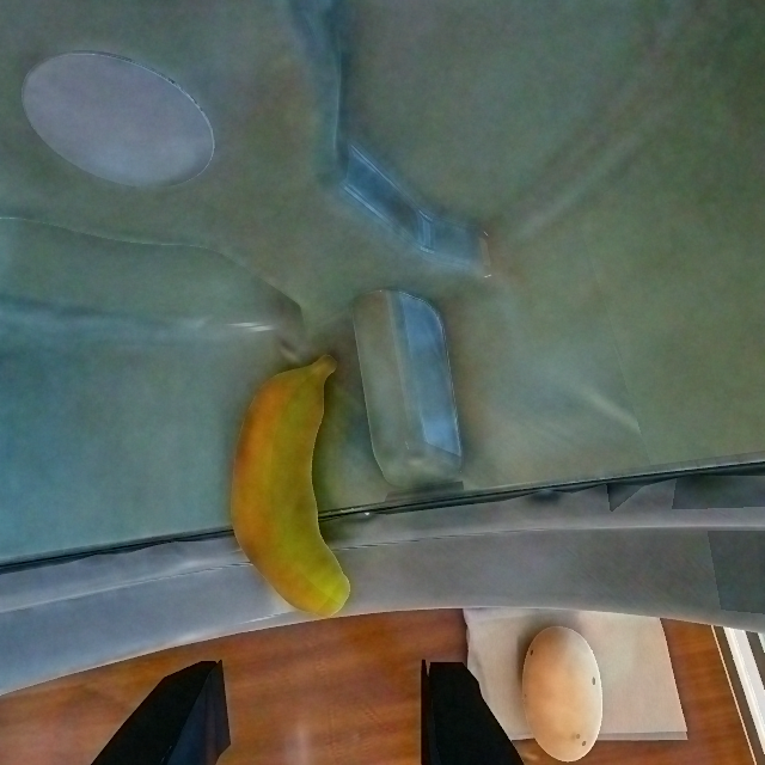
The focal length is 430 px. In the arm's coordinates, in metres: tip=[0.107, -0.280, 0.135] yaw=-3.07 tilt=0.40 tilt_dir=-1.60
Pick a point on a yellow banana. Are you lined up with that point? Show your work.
Yellow banana: pixel (283, 427)
Going straight down, the gripper lands at: (342, 603)
Offset right in the picture ~ -0.017 m
Offset up in the picture ~ 0.074 m
Picture right, in the arm's axes = (cos(yaw), sin(yaw)) = (cos(-3.07), sin(-3.07)) = (-0.997, -0.072)
Picture up, in the arm's axes = (-sin(yaw), cos(yaw)) = (0.072, -0.997)
Move = offset right * picture right + offset up * picture up = -0.017 * (-0.997, -0.072) + 0.074 * (0.072, -0.997) = (0.022, -0.073) m
Goal = tip + move = (0.107, -0.280) + (0.022, -0.073) = (0.129, -0.353) m
Length of the move = sqrt(0.022**2 + (-0.073)**2) = 0.076 m
Lined up (within 0.02 m)? 0.076 >= 0.02, so no
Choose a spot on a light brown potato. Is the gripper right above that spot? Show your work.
Light brown potato: pixel (577, 708)
Going straight down, the gripper lands at: (342, 603)
Offset right in the picture ~ 0.117 m
Offset up in the picture ~ -0.048 m
Picture right, in the arm's axes = (cos(yaw), sin(yaw)) = (cos(-3.07), sin(-3.07)) = (-0.997, -0.072)
Picture up, in the arm's axes = (-sin(yaw), cos(yaw)) = (0.072, -0.997)
Move = offset right * picture right + offset up * picture up = 0.117 * (-0.997, -0.072) + (-0.048) * (0.072, -0.997) = (-0.120, 0.039) m
Goal = tip + move = (0.107, -0.280) + (-0.120, 0.039) = (-0.013, -0.241) m
Length of the move = sqrt((-0.120)**2 + 0.039**2) = 0.126 m
Lined up (within 0.02 m)? 0.126 >= 0.02, so no
